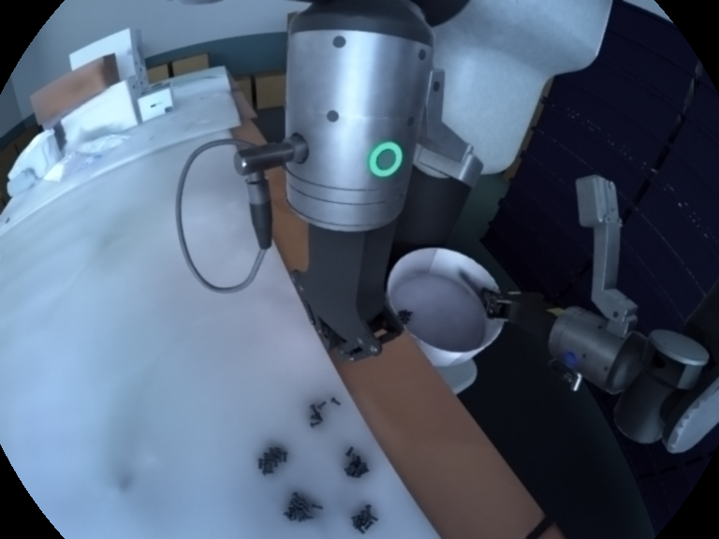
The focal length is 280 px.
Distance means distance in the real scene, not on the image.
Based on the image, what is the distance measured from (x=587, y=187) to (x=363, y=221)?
0.687ft

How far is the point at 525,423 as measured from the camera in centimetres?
89.4

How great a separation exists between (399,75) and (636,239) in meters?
1.256

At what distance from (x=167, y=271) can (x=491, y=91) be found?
1.340 ft

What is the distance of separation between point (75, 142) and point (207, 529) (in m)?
1.196

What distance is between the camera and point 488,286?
0.357m

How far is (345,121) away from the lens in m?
0.081

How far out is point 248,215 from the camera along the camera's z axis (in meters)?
0.371

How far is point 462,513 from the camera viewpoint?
16.2 cm

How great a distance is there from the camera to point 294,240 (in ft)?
1.154

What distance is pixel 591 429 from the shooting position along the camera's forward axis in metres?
0.842

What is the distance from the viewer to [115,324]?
234 mm

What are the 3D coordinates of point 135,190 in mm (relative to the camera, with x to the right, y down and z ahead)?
(-443, -156, 402)

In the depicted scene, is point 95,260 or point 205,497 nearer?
point 205,497

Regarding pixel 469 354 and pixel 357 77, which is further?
pixel 469 354

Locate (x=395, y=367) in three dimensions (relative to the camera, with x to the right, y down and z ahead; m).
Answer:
(0.035, 0.095, 0.255)

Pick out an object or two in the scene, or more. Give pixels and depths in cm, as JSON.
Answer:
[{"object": "white box", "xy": [162, 103], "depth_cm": 68.1}, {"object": "plastic bag", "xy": [76, 157], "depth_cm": 47.7}]

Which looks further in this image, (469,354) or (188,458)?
(469,354)
